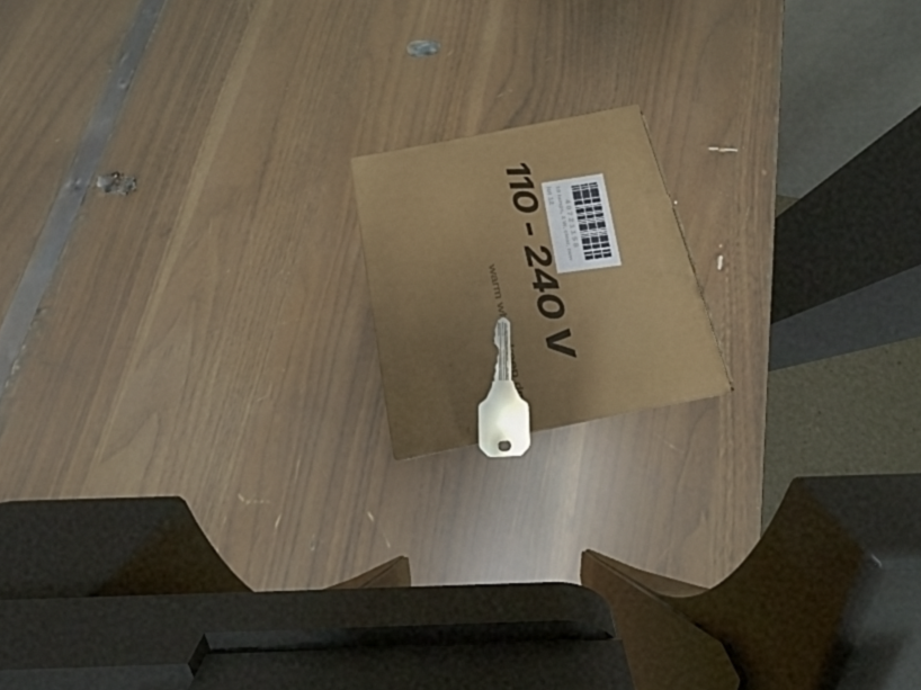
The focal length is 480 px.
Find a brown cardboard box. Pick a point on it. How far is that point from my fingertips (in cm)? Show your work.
Where the fingertips would meet: pixel (495, 566), depth ≈ 14.6 cm
Brown cardboard box: pixel (579, 214), depth ≈ 23.2 cm
Forward = object depth − fingertip depth = 23.2 − 14.6 = 8.6 cm
Right of the fingertips ≈ 4.0 cm
Down from the fingertips ≈ -12.4 cm
Straight-line distance = √(forward² + right² + down²) = √(8.6² + 4.0² + (-12.4)²) = 15.6 cm
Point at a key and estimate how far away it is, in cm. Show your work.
Location: (492, 415)
Opposite edges: (503, 317), (503, 456)
Span in the image = 456 − 317 = 139 px
True span ≈ 6.1 cm
Distance = focal length × true span / span in the image = 480 × 6.1 / 139 = 21.1 cm
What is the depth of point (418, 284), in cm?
22.4
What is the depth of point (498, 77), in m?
0.35
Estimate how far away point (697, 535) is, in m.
0.28
